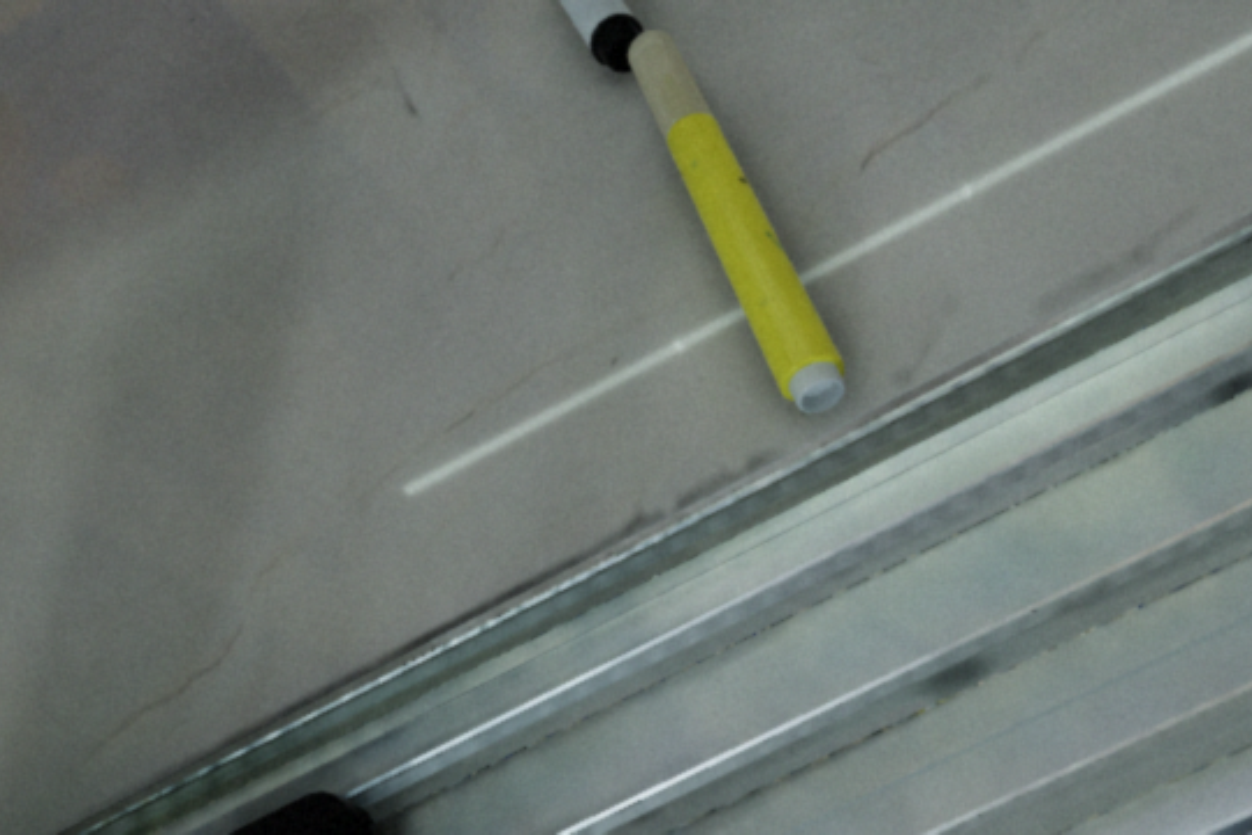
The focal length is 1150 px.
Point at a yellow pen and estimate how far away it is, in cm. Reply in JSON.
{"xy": [689, 142], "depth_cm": 30.6}
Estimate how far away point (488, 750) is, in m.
0.262
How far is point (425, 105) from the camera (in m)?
0.385
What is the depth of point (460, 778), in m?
0.261
